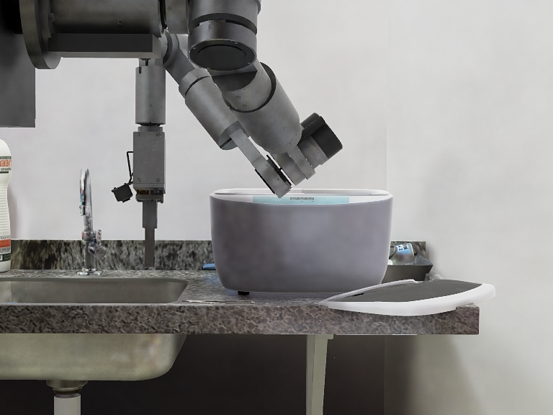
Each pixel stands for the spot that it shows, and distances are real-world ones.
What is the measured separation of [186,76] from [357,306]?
40.7 centimetres

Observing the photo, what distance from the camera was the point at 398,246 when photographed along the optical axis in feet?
6.059

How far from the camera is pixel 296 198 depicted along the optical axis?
1.519 m

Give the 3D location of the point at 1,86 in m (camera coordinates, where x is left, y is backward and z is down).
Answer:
(0.285, -1.043, -0.125)

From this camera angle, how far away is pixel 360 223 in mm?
1514

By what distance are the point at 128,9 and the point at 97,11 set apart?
3.3cm

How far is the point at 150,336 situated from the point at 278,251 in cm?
22.8

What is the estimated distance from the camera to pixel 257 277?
1.537m

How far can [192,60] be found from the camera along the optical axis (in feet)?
3.538

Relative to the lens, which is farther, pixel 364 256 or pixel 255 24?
pixel 364 256

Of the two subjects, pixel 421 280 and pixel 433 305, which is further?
pixel 421 280

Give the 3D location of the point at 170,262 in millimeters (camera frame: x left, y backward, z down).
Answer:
(200, -1886, 104)

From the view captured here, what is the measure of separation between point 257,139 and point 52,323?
389 mm

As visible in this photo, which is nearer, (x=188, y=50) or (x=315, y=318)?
(x=188, y=50)

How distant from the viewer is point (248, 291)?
61.41 inches

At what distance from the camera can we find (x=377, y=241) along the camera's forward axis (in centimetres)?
153.1

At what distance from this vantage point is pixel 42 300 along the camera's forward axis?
5.837 ft
